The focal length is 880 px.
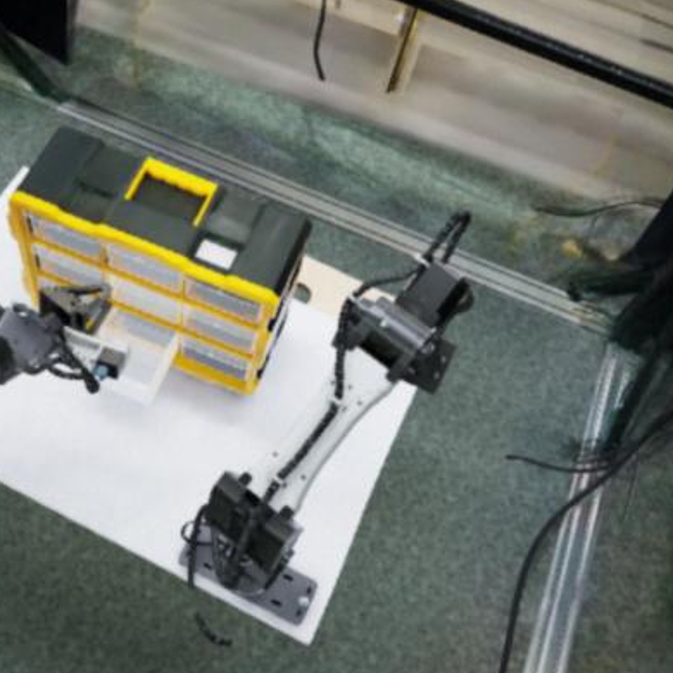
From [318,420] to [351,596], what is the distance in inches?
43.41

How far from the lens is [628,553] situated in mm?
2045

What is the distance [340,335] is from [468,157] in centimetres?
174.0

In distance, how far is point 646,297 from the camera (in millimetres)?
2138

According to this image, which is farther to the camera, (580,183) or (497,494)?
(580,183)

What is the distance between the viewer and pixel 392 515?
6.501 feet

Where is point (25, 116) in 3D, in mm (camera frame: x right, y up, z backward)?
(-853, 604, -2314)

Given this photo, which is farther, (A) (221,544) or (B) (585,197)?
(B) (585,197)

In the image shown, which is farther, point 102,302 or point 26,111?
point 26,111

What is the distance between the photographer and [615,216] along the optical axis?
8.234 ft

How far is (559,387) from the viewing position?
2.22 meters

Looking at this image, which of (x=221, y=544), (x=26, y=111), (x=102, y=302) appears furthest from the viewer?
(x=26, y=111)

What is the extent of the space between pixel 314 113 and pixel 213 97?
29.6 cm

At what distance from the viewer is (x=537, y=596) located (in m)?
1.96

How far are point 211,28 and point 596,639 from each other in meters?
1.93

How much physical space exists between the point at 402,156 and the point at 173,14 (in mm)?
832

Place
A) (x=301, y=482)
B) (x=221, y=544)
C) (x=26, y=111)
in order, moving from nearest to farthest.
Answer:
1. (x=301, y=482)
2. (x=221, y=544)
3. (x=26, y=111)

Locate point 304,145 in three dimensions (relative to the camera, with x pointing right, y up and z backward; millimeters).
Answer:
(-90, 535, -2437)

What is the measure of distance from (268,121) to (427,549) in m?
1.24

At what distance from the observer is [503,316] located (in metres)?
2.28

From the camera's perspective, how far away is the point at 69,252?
48.85 inches

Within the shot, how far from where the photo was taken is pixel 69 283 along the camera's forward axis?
52.08 inches

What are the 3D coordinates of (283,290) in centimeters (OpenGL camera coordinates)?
(-7.1, 6.2, -117.7)
